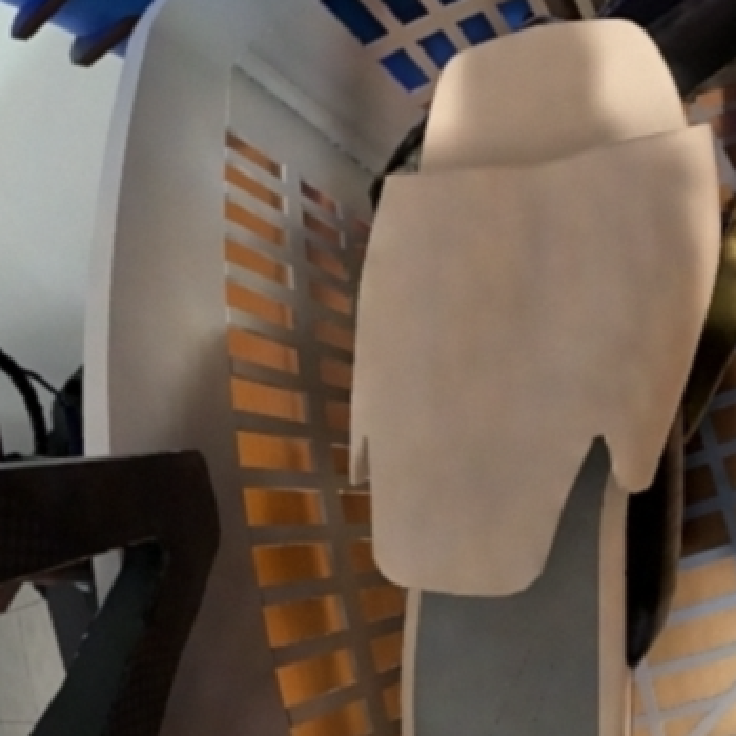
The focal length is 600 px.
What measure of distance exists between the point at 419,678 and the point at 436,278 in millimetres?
90

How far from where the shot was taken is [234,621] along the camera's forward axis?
12.0 centimetres

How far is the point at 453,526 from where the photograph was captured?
0.340ft

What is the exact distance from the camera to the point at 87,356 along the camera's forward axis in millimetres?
127

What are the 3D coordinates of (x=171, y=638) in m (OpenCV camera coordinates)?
(-0.025, 0.032, 0.066)

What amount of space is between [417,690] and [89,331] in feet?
0.362

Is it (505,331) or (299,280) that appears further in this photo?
(299,280)

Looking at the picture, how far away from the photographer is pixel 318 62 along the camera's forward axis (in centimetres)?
19.7

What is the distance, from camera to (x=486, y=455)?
0.351ft

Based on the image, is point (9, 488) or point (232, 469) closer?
point (9, 488)

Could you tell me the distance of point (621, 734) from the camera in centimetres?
9.9

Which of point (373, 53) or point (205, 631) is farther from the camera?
point (373, 53)

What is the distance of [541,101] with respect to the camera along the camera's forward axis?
14.3 centimetres

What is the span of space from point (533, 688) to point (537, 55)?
15.5cm

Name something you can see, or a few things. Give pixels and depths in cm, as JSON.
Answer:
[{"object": "beige slide", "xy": [476, 442], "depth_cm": 10.9}]

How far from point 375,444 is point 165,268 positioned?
0.068 metres

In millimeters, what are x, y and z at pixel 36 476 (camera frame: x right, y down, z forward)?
(-30, 9, 48)

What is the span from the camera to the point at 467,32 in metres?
0.241
